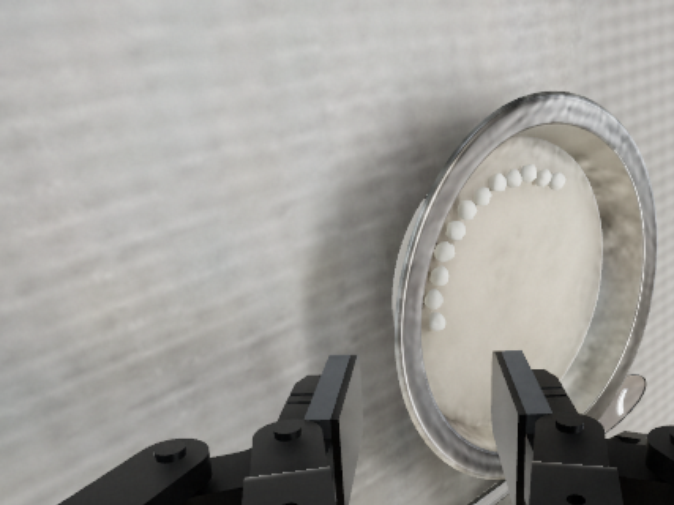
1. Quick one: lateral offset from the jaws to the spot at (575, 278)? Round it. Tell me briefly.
6 cm to the right or so.
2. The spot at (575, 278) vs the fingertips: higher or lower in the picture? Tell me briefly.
The spot at (575, 278) is higher in the picture.
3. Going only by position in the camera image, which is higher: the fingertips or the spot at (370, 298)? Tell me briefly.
In the camera image, the spot at (370, 298) appears higher than the fingertips.
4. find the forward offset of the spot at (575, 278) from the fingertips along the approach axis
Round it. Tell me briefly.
The spot at (575, 278): 11 cm.
